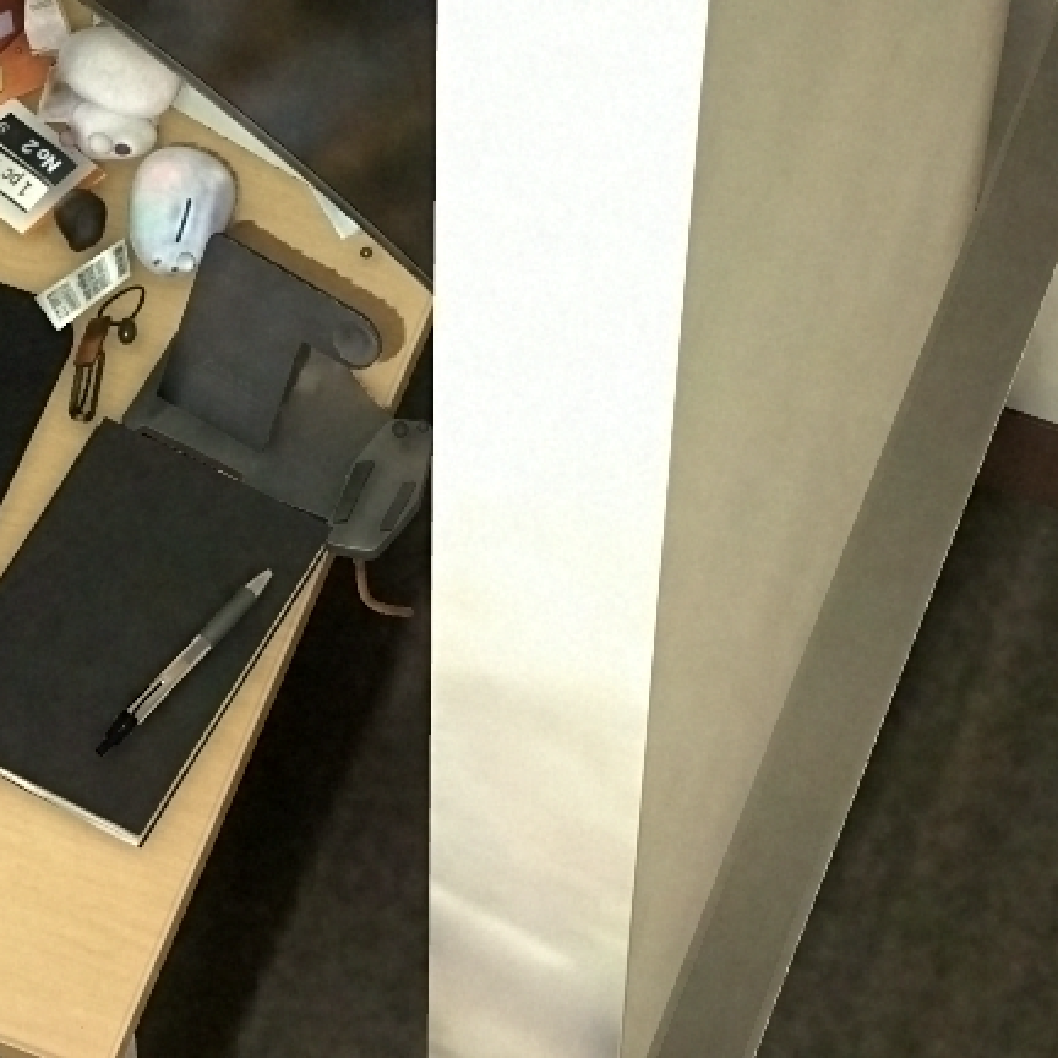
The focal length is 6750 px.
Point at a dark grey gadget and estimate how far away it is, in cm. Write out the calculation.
Position in the image: (275, 375)
Edge pixels: (179, 329), (425, 482)
Size in pixels = sqrt((425 - 179)^2 + (482 - 329)^2) = 290 px
Real size ≈ 16.2 cm
Depth = focal length * real size / size in pixels = 6750 * 16.2 / 290 = 377.1 cm
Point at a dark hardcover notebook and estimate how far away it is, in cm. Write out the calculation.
Position in the image: (108, 623)
Edge pixels: (21, 788), (219, 470)
Size in pixels = sqrt((219 - 21)^2 + (788 - 470)^2) = 375 px
Real size ≈ 21.8 cm
Depth = focal length * real size / size in pixels = 6750 * 21.8 / 375 = 392.4 cm
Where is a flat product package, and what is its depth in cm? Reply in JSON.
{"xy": [23, 175], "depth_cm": 384.7}
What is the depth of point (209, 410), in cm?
377.3
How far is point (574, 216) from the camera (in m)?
2.937
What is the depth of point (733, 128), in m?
2.946
